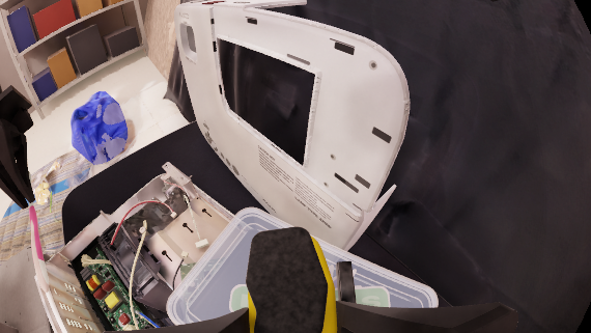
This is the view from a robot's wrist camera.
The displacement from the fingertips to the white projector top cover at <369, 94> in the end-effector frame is 1.5 in right, 4.2 in up and 0.3 in forward.
